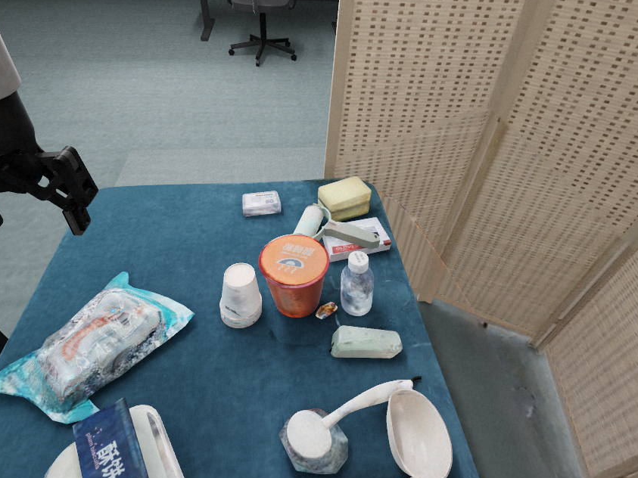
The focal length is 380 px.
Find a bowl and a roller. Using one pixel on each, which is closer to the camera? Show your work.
Bowl: at (416, 427), depth ≈ 56.0 cm
Roller: at (334, 229), depth ≈ 80.2 cm
Compare the depths: 56.0 < 80.2
Closer to the camera: bowl
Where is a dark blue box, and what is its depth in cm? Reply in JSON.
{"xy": [113, 432], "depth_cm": 44.7}
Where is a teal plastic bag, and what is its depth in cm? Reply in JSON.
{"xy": [118, 344], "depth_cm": 59.0}
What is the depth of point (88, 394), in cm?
56.6
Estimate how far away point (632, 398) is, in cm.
100.5
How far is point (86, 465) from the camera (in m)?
0.421
